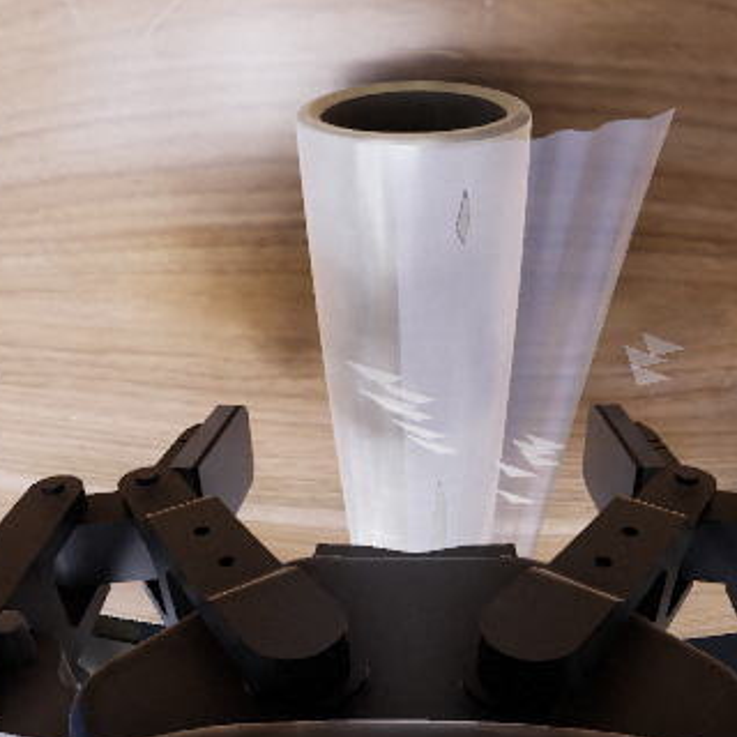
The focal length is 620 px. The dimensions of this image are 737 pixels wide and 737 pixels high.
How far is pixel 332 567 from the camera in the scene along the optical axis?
8.7 cm

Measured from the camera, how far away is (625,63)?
0.384ft

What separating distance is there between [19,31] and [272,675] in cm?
15.0

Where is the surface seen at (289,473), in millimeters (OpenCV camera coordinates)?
(-28, 36, 210)

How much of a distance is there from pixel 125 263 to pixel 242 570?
0.11m

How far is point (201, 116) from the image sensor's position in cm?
13.3

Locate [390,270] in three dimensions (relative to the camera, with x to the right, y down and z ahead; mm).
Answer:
(4, -17, 106)

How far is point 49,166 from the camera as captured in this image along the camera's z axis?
0.467ft

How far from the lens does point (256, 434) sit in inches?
7.82

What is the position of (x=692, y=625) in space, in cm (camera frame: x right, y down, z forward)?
(17.0, 13.9, 27.7)

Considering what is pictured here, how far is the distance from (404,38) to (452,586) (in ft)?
0.35

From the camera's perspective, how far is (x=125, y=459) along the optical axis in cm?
21.3

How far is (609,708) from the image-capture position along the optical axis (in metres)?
0.06

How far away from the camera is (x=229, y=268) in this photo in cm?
15.9

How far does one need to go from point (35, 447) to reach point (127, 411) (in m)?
0.06

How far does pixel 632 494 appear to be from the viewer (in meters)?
0.11

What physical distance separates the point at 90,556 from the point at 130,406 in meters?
0.10
